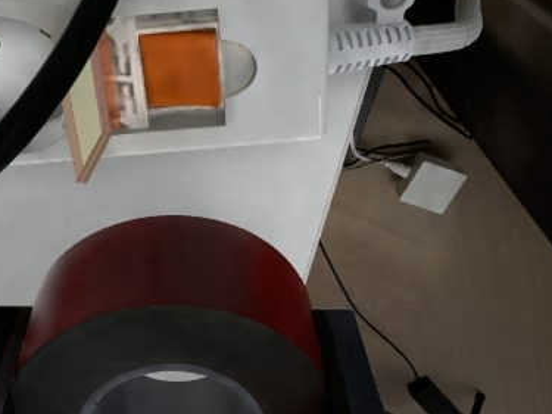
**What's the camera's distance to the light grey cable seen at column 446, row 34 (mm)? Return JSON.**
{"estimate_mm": 217}

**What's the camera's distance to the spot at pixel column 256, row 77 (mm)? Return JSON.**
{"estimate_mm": 184}

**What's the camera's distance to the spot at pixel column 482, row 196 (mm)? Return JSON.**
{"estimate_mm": 1187}

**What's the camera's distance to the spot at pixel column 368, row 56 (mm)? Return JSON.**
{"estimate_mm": 204}

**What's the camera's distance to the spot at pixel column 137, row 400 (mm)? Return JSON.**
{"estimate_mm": 131}

